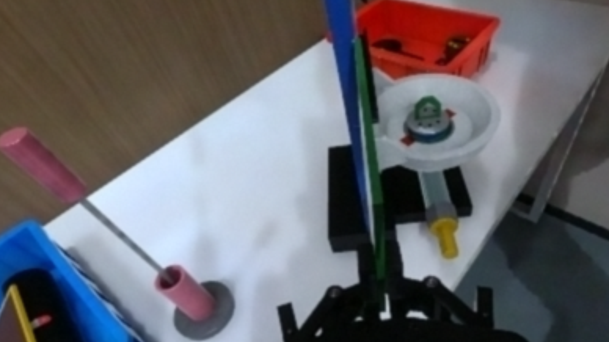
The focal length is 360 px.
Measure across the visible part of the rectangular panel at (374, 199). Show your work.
Actual size ≈ 14.9 cm
Edges: (358, 37), (386, 308)
Size in pixels = √((386 − 358)² + (308 − 37)²) = 272 px
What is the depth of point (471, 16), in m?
0.61
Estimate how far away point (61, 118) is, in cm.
47.3
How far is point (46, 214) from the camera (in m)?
0.51
